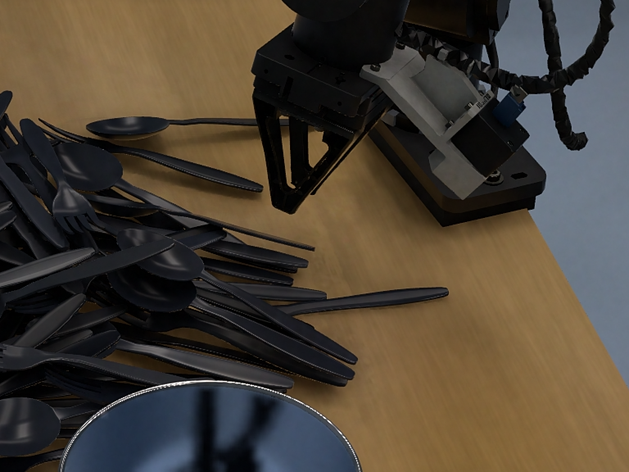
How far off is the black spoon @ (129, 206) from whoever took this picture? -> About 1.45 m.
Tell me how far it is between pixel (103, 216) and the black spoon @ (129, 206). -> Straight line: 0.02 m.
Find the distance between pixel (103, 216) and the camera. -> Close to 1.46 m.
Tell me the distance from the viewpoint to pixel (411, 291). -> Maybe 1.44 m.
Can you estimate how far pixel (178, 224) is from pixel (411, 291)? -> It's about 0.14 m.
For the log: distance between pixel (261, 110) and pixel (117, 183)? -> approx 0.14 m
